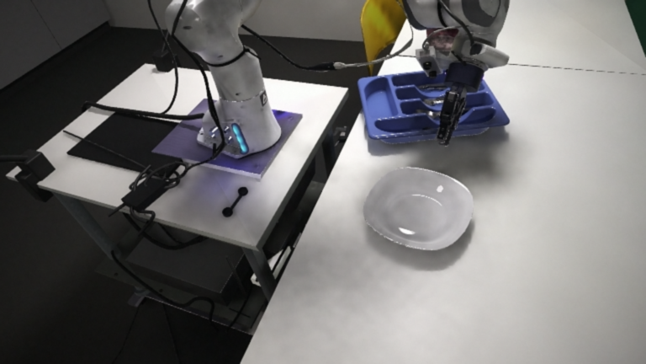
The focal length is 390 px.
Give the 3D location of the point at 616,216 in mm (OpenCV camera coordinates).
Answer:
(588, 70, 778)

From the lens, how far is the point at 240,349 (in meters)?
1.416

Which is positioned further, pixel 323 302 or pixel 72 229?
pixel 72 229

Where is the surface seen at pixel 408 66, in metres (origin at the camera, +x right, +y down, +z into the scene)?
(0.276, -0.372, 1.255)

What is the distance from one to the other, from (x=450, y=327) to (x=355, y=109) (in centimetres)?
184.1

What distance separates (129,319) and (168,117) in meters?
0.920

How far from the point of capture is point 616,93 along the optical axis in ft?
3.447

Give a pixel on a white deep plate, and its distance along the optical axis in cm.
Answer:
[400,209], 84.4 cm

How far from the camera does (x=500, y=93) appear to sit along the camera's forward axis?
110.3 cm

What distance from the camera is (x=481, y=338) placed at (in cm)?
64.2

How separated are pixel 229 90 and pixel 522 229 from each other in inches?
27.00

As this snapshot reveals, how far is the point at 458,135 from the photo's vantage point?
984 millimetres

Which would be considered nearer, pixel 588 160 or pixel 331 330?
pixel 331 330

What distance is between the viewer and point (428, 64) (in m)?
0.838

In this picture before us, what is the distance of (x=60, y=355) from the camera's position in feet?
4.827

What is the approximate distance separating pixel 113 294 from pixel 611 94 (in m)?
1.900

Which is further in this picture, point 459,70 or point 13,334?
point 13,334

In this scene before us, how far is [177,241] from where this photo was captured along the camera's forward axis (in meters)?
1.275
